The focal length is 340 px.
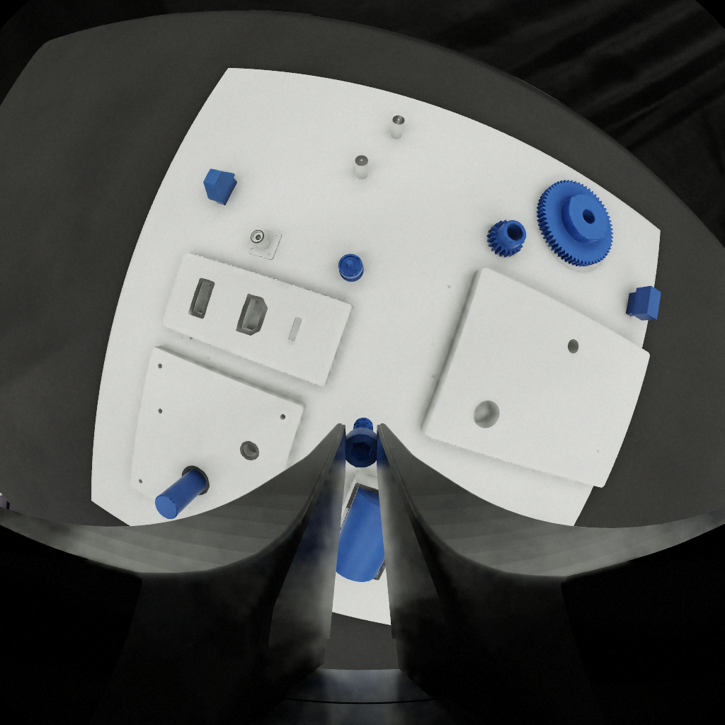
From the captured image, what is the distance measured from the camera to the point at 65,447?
0.710 feet

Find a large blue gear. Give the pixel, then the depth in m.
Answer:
[563, 207], 0.182 m

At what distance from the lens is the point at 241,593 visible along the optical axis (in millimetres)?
22

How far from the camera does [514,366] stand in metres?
0.189

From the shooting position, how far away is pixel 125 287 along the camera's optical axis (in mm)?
201

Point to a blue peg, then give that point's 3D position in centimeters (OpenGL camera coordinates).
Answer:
(177, 494), at (-10.8, -7.7, -16.7)

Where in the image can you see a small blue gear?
(507, 245)

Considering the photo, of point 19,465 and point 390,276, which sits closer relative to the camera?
point 390,276

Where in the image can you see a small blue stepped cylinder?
(351, 268)

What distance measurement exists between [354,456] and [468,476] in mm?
125

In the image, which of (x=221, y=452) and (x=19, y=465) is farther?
(x=19, y=465)

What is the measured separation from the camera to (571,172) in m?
0.192

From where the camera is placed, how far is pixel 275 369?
20.4 cm

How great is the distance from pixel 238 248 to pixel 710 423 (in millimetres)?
454

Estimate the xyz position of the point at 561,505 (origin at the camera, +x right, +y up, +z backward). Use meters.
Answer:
(0.150, -0.108, -0.209)

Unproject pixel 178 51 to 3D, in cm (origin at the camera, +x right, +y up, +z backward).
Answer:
(-17.5, 29.6, -19.0)

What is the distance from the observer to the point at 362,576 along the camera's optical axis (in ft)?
0.589

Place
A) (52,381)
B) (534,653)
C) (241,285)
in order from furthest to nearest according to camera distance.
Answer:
(52,381), (241,285), (534,653)

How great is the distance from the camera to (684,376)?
0.208 metres

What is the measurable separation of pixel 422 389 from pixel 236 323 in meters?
0.119

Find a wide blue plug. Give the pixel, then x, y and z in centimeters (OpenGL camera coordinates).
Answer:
[643, 296], at (19.8, 4.7, -17.8)

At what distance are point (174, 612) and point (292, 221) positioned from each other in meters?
0.213
